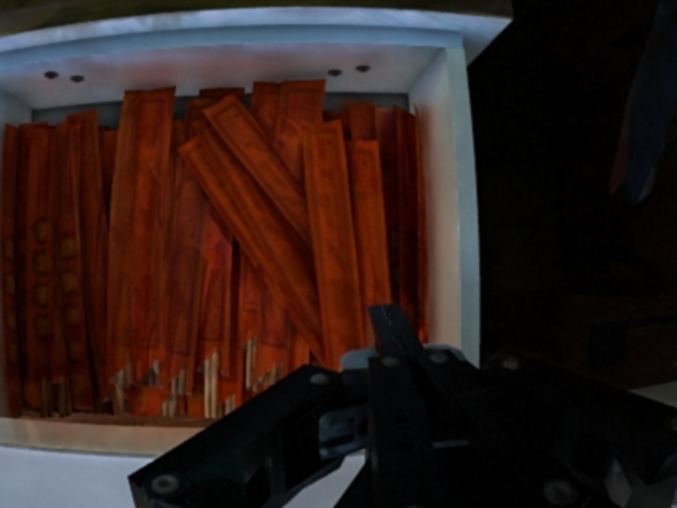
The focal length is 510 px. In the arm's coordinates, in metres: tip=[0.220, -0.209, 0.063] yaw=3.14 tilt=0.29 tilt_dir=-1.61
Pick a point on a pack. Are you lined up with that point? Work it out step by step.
Pack: pixel (67, 236)
Spot straight below the gripper: (334, 293)
Offset right in the image ≈ -0.192 m
Offset up in the image ≈ 0.045 m
Image right, in the arm's axes = (cos(yaw), sin(yaw)) = (cos(3.14), sin(3.14)) = (-1.000, 0.002)
Image up, in the arm's axes = (-sin(yaw), cos(yaw)) = (-0.002, -1.000)
Move = offset right · image right + offset up · image up = -0.192 · (-1.000, 0.002) + 0.045 · (-0.002, -1.000) = (0.192, -0.045) m
Goal = tip + move = (0.220, -0.209) + (0.192, -0.045) = (0.412, -0.254) m
Distance to move = √(0.192² + (-0.045)²) = 0.197 m
Lined up (within 0.02 m)? 0.197 ≥ 0.02, so no
